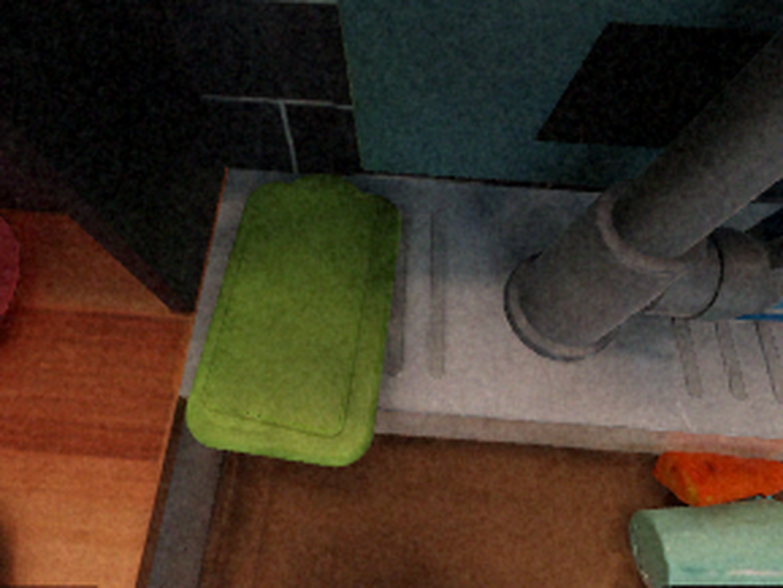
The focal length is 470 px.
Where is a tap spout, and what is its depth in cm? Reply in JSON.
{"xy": [759, 128], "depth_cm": 9.6}
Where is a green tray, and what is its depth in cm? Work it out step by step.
Position in the image: (312, 296)
Endpoints: (274, 457), (318, 173)
Span in pixels = sqrt((318 - 274)**2 + (457 - 173)**2) = 287 px
Actual span ~ 12.7 cm
Depth = focal length * actual span / span in pixels = 470 * 12.7 / 287 = 20.8 cm
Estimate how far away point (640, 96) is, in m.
0.129
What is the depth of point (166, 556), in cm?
19.6
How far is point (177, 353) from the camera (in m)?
0.201
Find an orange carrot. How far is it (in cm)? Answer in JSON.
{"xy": [713, 486], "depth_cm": 23.1}
